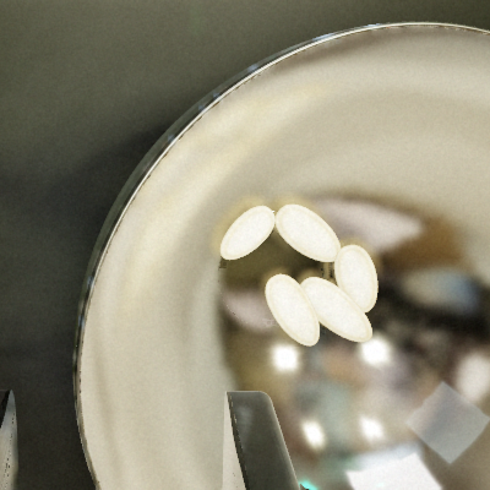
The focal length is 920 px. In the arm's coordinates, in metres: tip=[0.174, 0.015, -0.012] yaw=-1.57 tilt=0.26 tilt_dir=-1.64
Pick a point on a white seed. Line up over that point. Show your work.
White seed: at (295, 322)
Spot straight below the gripper: (79, 370)
Offset right in the image ≈ 0.063 m
Offset up in the image ≈ -0.011 m, ignoring height (the point only appears above the landing spot because of the viewpoint)
Image right, in the arm's axes = (cos(yaw), sin(yaw)) = (cos(-1.57), sin(-1.57)) = (0.001, -1.000)
Image up, in the arm's axes = (-sin(yaw), cos(yaw)) = (1.000, 0.001)
Move = offset right × image right + offset up × image up = 0.063 × (0.001, -1.000) + (-0.011) × (1.000, 0.001) = (-0.011, -0.063) m
Target = tip + move = (0.174, 0.015) + (-0.011, -0.063) = (0.163, -0.048) m
Length of the move = √((-0.011)² + (-0.063)²) = 0.064 m
Lined up before the move (within 0.02 m)? 0.064 ≥ 0.02, so no
